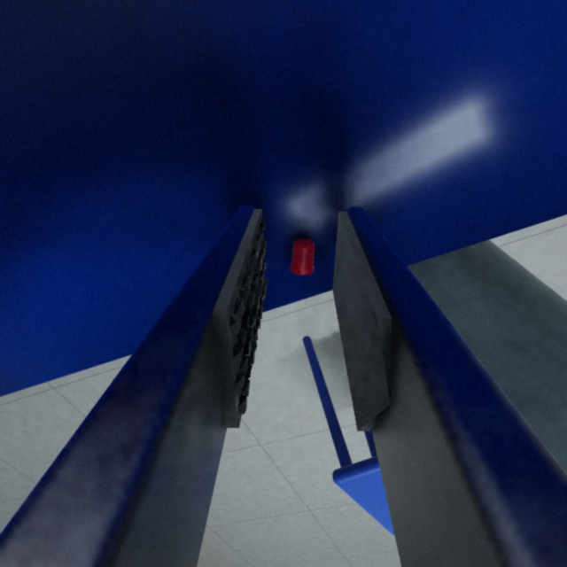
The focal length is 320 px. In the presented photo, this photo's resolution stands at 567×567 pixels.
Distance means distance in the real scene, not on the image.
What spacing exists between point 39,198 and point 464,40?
132 mm

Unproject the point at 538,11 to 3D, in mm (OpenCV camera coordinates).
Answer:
(61, -65, 78)

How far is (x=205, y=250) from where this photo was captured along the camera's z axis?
11.4 centimetres

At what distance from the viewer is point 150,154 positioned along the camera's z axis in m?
0.10

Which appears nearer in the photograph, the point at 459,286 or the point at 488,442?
the point at 488,442

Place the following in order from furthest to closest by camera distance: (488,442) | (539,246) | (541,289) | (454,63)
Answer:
(539,246), (541,289), (454,63), (488,442)

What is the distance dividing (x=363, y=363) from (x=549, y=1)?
0.10 meters

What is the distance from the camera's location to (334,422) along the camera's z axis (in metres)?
0.80

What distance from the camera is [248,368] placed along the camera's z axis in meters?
0.06

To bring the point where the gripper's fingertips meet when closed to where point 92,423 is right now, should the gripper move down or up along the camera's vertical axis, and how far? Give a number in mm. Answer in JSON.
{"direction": "down", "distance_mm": 22}

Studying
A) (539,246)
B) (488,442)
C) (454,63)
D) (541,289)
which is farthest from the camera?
(539,246)

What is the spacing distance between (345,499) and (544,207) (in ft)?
6.09

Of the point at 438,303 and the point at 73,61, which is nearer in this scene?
the point at 73,61

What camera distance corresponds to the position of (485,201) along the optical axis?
10.2cm

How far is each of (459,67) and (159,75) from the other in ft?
0.26

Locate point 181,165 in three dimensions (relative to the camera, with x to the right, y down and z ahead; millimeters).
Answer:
(-31, -36, 99)

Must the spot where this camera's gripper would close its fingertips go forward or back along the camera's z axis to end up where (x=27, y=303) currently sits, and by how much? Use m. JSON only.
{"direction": "forward", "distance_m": 0.036}

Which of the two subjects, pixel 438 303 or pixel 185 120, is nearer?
pixel 185 120

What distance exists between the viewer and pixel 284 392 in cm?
120.8

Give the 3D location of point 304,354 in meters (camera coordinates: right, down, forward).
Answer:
(0.071, 0.244, 1.107)

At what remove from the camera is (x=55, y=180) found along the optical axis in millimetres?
103

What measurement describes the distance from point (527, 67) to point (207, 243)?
0.10 meters

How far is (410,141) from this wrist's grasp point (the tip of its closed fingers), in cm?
4.5

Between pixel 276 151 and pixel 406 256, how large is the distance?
56mm

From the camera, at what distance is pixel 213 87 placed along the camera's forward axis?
0.09 m

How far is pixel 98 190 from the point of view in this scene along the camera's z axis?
10.5cm

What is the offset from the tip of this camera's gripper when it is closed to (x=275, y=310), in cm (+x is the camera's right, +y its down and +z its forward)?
(-2.8, 9.4, 92.2)
